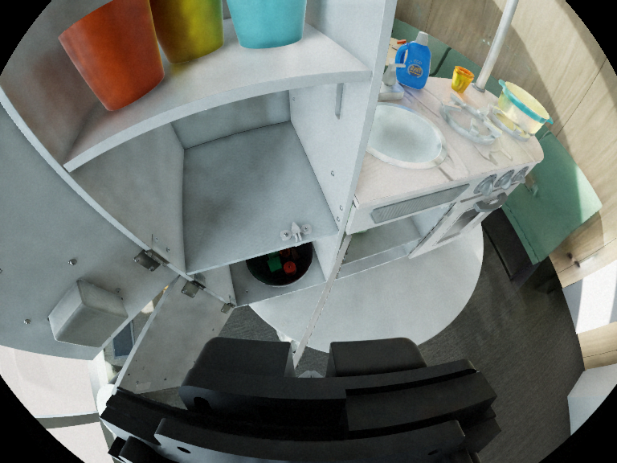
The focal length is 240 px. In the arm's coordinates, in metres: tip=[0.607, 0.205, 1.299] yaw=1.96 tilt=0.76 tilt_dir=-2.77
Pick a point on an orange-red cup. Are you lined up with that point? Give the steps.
Orange-red cup: at (119, 59)
Where the gripper would land, going straight down: (309, 351)
Error right in the image ~ -0.128 m
Error up in the image ~ 0.165 m
Image right, in the arm's axes = (cos(yaw), sin(yaw)) = (cos(1.96), sin(1.96)) = (-0.379, 0.925)
Image up, in the arm's axes = (-sin(yaw), cos(yaw)) = (-0.925, -0.379)
Move = error right * image right + error up * image up = -0.128 * (-0.379, 0.925) + 0.165 * (-0.925, -0.379) = (-0.104, -0.181) m
Goal = tip + move = (0.607, 0.205) + (-0.104, -0.181) = (0.503, 0.024) m
Distance to move = sqrt((-0.104)**2 + (-0.181)**2) = 0.209 m
Lined up (within 0.02 m)? 0.209 >= 0.02, so no
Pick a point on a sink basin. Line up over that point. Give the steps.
Sink basin: at (417, 148)
Where the gripper would land, going straight down: (309, 351)
Error right in the image ~ 0.192 m
Error up in the image ~ 0.328 m
Image right, in the arm's axes = (cos(yaw), sin(yaw)) = (cos(1.96), sin(1.96)) = (-0.379, 0.925)
Image up, in the arm's axes = (-sin(yaw), cos(yaw)) = (-0.925, -0.379)
Move = error right * image right + error up * image up = 0.192 * (-0.379, 0.925) + 0.328 * (-0.925, -0.379) = (-0.376, 0.053) m
Goal = tip + move = (0.607, 0.205) + (-0.376, 0.053) = (0.231, 0.258) m
Distance to move = sqrt((-0.376)**2 + 0.053**2) = 0.380 m
Lined up to begin with (within 0.02 m)? 0.380 >= 0.02, so no
